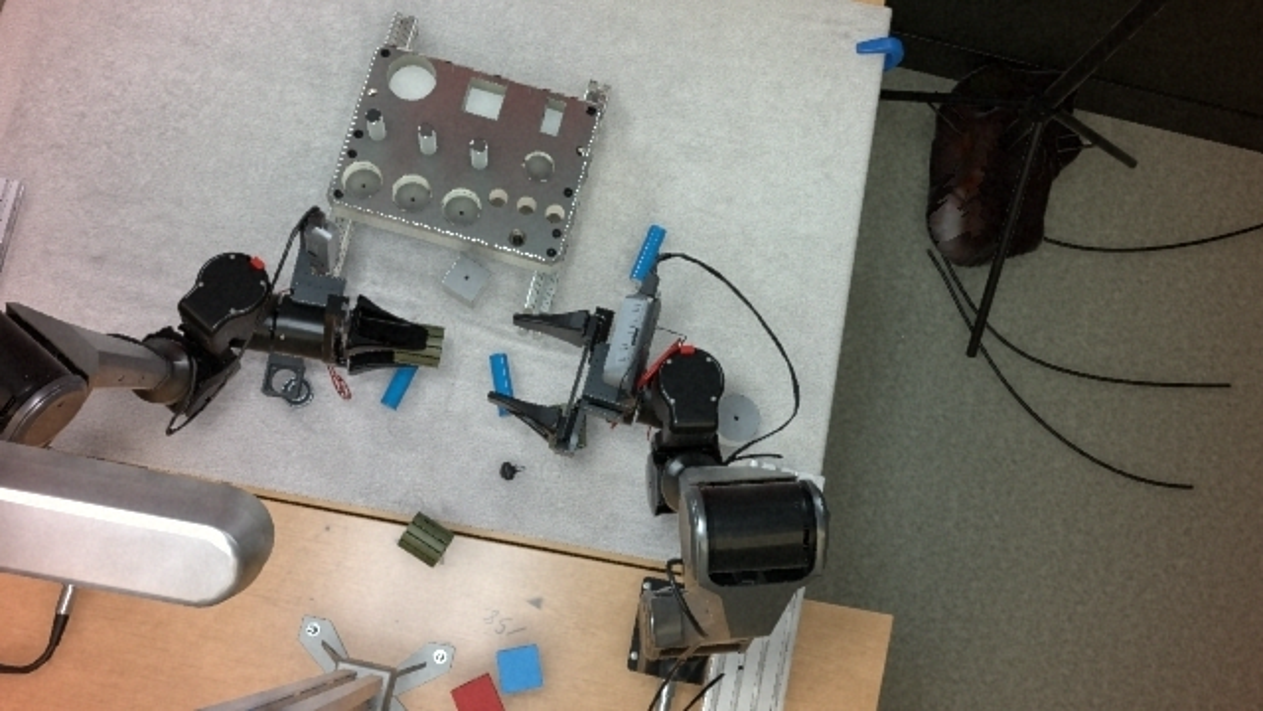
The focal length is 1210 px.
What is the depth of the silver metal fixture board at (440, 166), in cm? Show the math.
Real span ~ 24.7 cm
Edge pixels: (345, 140), (578, 205)
Apparent span = sqrt((578 - 345)**2 + (205 - 140)**2) = 242 px
Depth = focal length * real span / apparent span = 1210 * 24.7 / 242 = 123.5 cm
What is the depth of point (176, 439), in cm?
122.1
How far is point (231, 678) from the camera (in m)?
1.183
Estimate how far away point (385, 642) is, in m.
1.206
